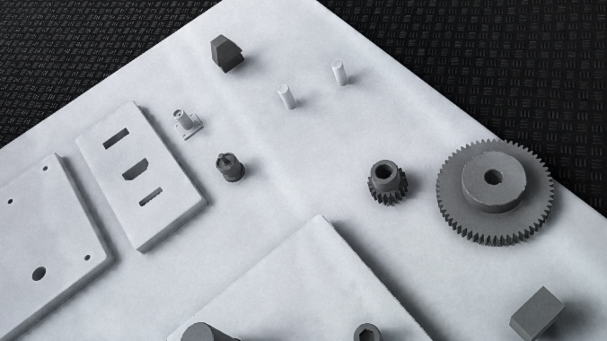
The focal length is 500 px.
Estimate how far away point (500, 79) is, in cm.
33.4
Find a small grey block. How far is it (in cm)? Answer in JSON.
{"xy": [527, 325], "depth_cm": 22.0}
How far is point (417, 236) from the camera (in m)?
0.280
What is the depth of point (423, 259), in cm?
27.2
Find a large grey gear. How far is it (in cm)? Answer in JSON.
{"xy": [497, 197], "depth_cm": 26.0}
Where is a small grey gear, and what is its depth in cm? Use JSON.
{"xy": [383, 186], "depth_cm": 28.1}
